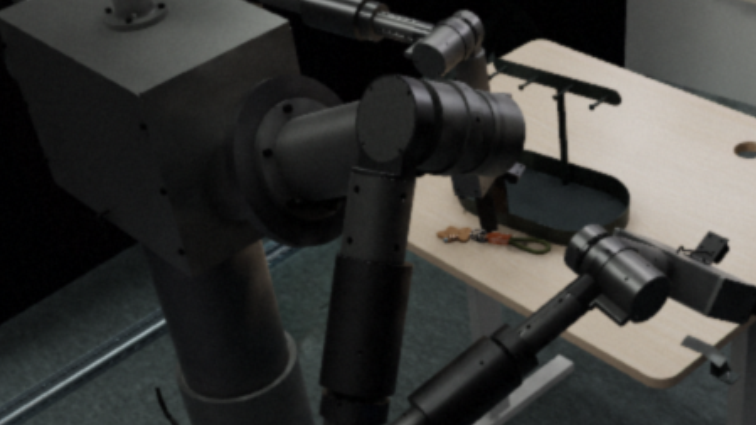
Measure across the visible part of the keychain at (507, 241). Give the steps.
Actual size ≈ 17.9 cm
Edges: (437, 232), (550, 247)
Size in the image = √((550 − 437)² + (247 − 232)²) = 114 px
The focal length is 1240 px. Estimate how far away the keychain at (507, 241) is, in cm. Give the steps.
Depth = focal length × actual size / size in the image = 1240 × 17.9 / 114 = 194.7 cm
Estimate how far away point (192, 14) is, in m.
1.265
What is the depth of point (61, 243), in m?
2.980
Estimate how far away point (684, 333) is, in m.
1.685
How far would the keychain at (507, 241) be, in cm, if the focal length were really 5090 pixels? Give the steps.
Depth = focal length × actual size / size in the image = 5090 × 17.9 / 114 = 799.2 cm
